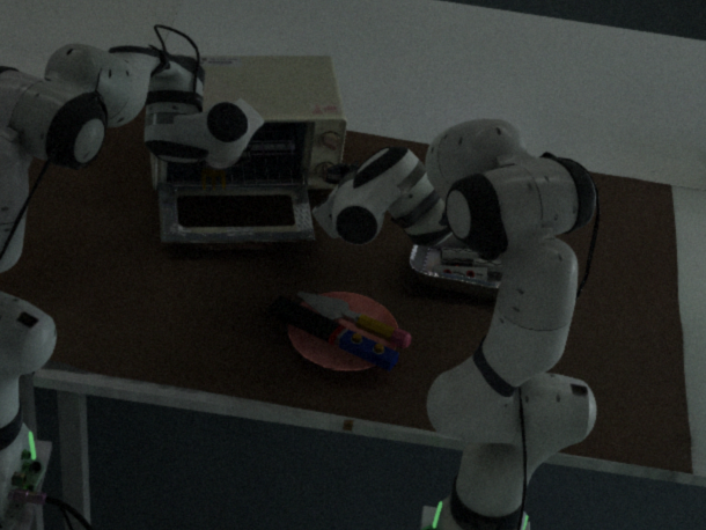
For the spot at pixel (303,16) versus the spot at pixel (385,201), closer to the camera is the spot at pixel (385,201).
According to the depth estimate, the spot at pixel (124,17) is 3.23 m from the camera.
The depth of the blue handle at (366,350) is 2.44 m.
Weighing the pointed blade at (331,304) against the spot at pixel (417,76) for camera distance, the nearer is the pointed blade at (331,304).
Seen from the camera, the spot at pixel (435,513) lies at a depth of 2.40 m.
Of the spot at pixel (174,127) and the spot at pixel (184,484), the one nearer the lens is the spot at pixel (174,127).
